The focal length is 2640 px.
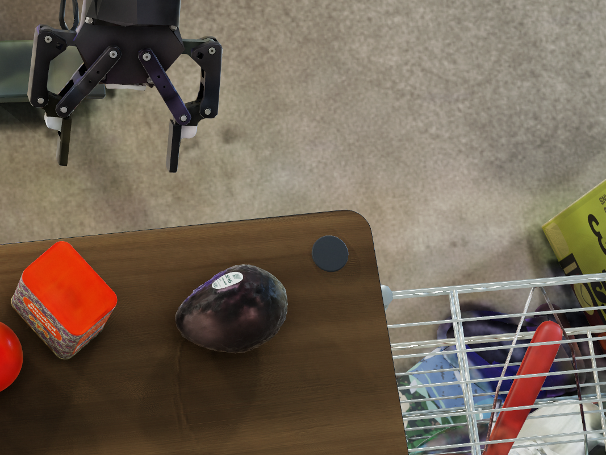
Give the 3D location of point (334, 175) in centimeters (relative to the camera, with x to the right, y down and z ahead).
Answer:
(4.3, -7.0, 353.8)

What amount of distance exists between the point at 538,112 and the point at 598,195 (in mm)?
280

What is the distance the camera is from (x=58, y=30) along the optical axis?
199.1cm

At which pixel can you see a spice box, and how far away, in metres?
(60, 343), 1.932 metres

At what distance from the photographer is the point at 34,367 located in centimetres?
195.9

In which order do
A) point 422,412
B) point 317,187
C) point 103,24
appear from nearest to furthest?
1. point 103,24
2. point 422,412
3. point 317,187

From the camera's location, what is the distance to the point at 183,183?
349.3 centimetres

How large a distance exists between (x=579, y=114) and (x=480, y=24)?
18.4 cm

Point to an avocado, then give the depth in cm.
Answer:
[233,294], 193.5 cm

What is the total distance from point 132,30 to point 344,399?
32.1 centimetres

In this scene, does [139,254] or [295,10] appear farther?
[295,10]

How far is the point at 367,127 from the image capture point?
11.688 ft

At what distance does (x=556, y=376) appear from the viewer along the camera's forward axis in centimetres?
352.3

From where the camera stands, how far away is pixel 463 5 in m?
3.63

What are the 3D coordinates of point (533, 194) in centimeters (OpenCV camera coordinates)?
(31.4, -4.4, 358.9)

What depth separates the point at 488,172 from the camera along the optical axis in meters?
3.58

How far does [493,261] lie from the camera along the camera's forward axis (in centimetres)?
355.5

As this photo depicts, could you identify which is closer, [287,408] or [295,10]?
[287,408]

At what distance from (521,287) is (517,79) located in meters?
1.10
